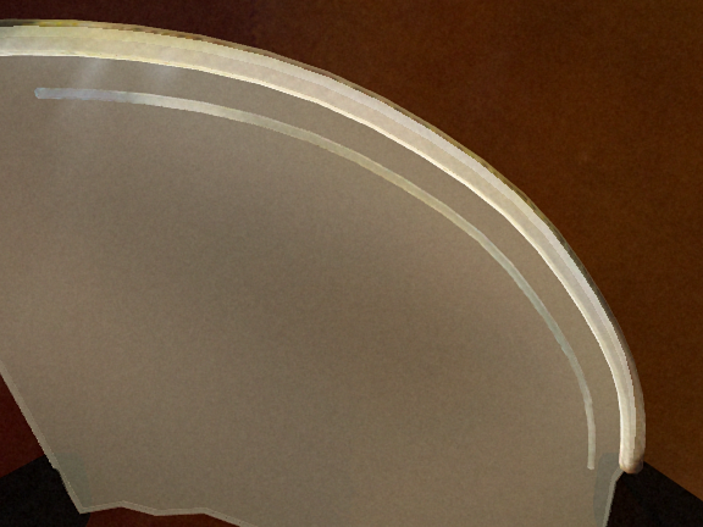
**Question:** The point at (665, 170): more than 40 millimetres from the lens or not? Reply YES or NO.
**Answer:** YES

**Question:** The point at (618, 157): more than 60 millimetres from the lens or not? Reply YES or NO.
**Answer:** YES

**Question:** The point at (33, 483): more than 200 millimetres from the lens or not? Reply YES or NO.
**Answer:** NO

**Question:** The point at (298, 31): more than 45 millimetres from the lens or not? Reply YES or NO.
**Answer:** YES

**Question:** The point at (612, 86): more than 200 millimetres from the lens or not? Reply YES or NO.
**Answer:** NO

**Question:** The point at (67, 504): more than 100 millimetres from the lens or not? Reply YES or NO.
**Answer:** NO

